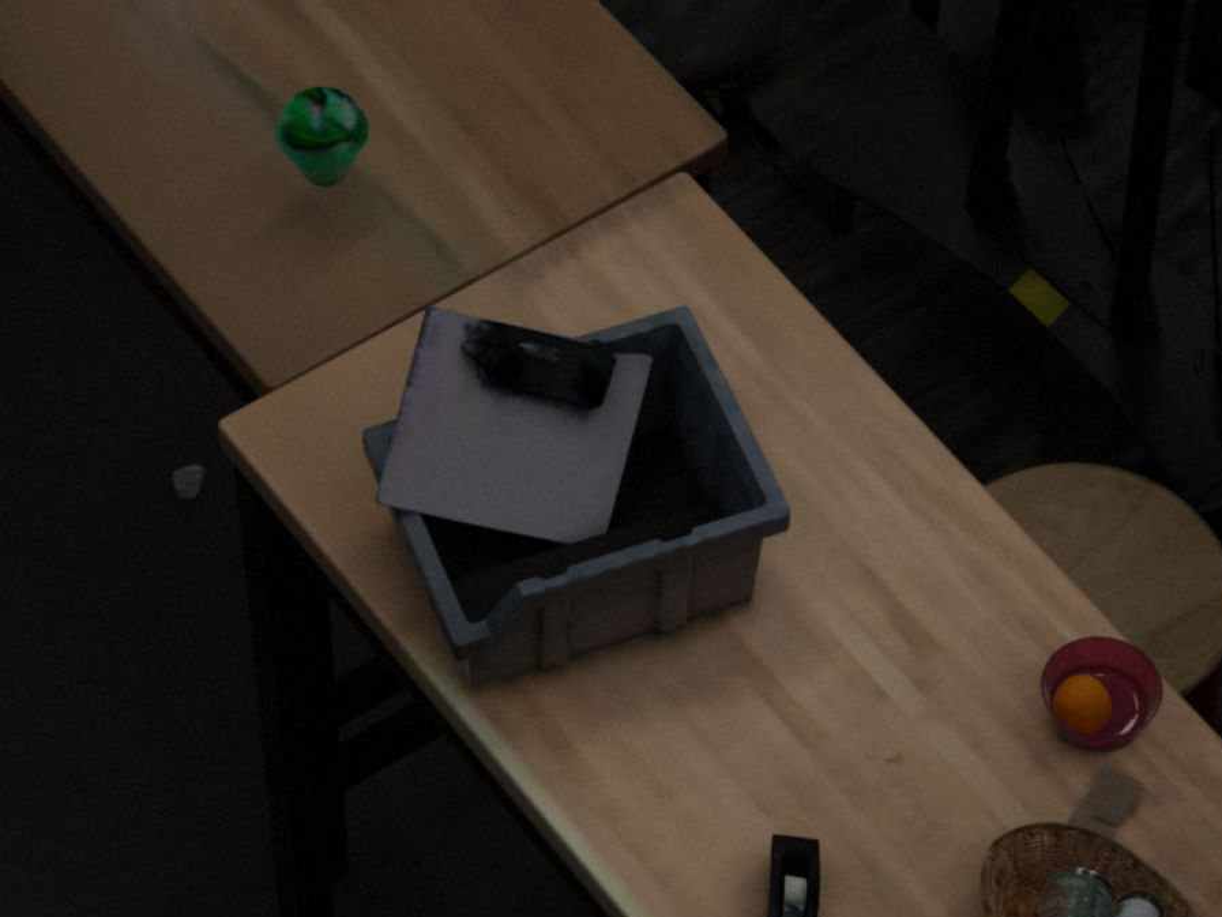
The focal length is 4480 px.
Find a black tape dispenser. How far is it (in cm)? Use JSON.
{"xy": [789, 867], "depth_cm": 424.5}
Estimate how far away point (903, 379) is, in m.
5.941
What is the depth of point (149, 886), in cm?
544.5
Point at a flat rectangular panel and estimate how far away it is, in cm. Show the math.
Position in the image: (549, 439)
Endpoints: (490, 528), (536, 329)
Size in the image = √((536 - 490)² + (528 - 329)²) = 204 px
Actual size ≈ 20.1 cm
Distance = focal length · actual size / size in the image = 4480 · 20.1 / 204 = 441.4 cm
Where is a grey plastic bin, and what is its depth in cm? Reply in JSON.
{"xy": [555, 630], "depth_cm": 435.2}
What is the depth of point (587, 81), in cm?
487.2
